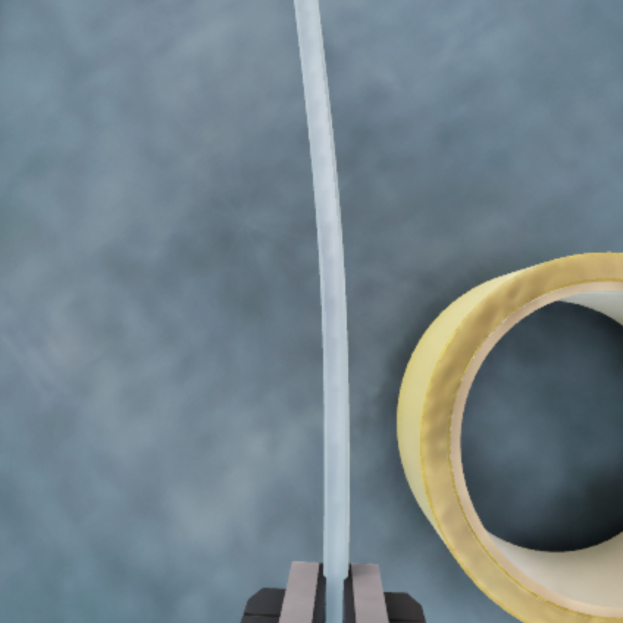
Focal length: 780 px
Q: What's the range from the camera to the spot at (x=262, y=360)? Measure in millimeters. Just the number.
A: 260
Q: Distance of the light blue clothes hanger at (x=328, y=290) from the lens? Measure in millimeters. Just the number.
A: 139
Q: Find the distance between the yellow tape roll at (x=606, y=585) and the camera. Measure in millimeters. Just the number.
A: 224
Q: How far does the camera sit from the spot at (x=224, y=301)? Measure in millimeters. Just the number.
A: 260
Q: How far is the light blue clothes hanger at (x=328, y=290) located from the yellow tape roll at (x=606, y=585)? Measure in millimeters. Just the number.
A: 141
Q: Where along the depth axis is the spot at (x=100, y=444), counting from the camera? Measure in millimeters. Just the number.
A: 258
